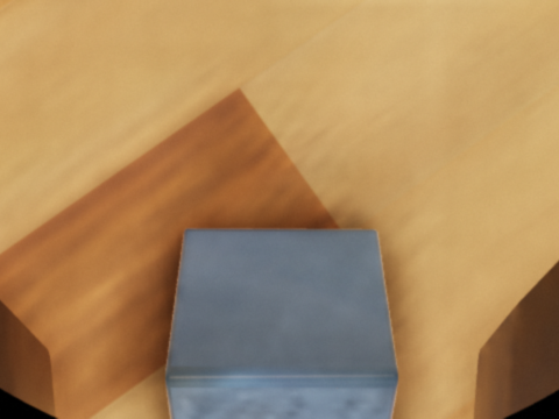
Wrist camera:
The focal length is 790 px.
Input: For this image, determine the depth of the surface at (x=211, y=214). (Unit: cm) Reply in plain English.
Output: The camera sees the surface at (x=211, y=214) at a depth of 12.1 cm.
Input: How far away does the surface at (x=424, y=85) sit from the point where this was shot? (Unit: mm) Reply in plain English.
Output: The camera is separated from the surface at (x=424, y=85) by 123 mm.
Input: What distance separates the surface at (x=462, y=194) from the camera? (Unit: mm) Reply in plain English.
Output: Relative to the camera, the surface at (x=462, y=194) sits at a depth of 122 mm.
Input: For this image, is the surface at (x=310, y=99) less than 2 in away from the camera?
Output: No
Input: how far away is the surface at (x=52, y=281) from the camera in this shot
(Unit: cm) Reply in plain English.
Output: The z-distance from the camera to the surface at (x=52, y=281) is 12.0 cm.
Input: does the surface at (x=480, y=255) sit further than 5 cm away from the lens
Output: Yes
